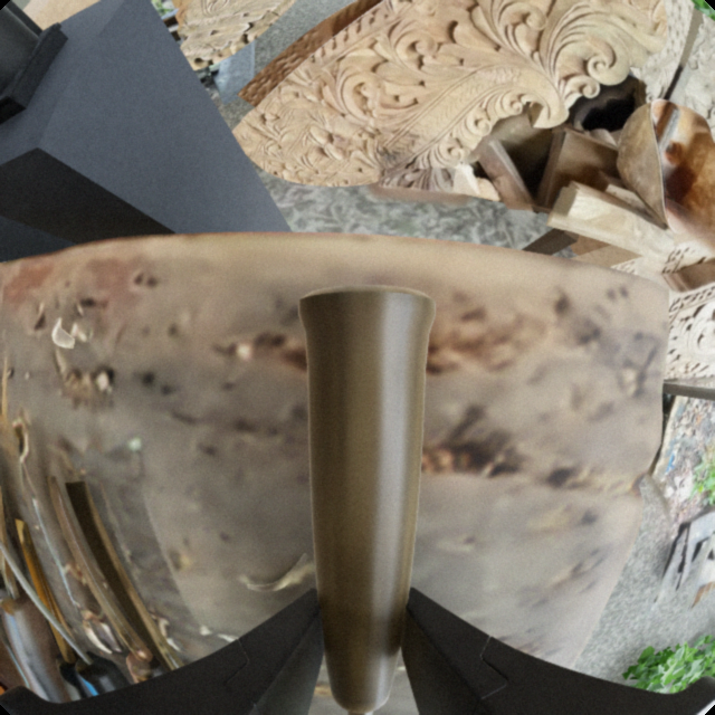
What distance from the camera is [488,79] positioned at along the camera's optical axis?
0.500 meters

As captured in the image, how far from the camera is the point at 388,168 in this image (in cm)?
80.5

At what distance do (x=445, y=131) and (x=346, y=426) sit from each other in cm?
82.7

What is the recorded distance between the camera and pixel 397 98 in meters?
0.605

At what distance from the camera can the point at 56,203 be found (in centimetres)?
15.8

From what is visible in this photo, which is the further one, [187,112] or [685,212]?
[685,212]

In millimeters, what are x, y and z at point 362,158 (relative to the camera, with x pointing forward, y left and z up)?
(790, -13, 519)

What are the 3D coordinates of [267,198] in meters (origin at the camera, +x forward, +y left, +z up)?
(0.457, 0.132, 0.235)

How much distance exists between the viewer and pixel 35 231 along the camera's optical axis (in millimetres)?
404

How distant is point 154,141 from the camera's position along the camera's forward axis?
7.21 inches

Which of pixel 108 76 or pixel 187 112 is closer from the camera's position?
pixel 108 76

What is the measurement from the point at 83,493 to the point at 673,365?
1319mm

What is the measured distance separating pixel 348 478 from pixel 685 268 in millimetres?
1141

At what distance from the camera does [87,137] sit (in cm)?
12.2

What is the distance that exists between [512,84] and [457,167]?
27.5 cm

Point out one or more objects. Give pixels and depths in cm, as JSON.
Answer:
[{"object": "olive-brown handled chisel", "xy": [356, 337], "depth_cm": 5.5}]

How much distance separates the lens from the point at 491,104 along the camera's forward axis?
55.4 cm

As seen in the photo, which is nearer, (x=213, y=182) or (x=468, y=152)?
(x=213, y=182)
